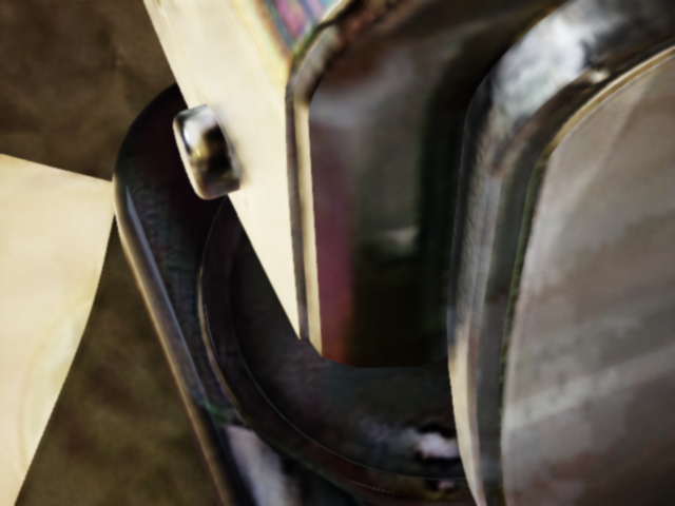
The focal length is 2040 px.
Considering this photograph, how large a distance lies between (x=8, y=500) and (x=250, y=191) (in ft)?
0.863

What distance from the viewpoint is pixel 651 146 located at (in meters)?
0.303

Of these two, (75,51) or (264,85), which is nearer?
(264,85)

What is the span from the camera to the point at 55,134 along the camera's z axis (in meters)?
0.648

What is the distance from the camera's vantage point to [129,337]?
0.618 m

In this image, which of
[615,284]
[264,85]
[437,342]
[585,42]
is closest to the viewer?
[585,42]

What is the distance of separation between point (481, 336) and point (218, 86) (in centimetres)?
6.2

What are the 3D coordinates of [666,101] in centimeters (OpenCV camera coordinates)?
(4.7, -2.2, 29.1)

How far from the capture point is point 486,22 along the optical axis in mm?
279

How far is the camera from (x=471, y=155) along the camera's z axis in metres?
0.303

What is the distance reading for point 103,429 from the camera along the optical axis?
1.989 feet

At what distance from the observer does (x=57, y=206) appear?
2.073 ft

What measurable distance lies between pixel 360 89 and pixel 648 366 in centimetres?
13.2

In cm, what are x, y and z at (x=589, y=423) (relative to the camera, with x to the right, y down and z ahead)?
(5.1, 3.5, 41.6)

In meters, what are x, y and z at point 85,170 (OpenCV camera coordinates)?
(-0.079, -0.026, 0.642)

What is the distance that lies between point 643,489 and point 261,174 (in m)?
0.178

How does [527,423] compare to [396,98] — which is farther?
[527,423]

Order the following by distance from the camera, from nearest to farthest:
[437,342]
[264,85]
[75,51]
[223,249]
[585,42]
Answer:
[585,42]
[264,85]
[437,342]
[223,249]
[75,51]

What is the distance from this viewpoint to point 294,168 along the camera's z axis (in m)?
0.314

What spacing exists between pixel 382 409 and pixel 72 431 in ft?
0.329

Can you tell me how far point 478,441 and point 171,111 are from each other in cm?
23.3

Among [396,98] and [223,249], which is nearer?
[396,98]

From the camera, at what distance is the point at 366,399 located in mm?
568
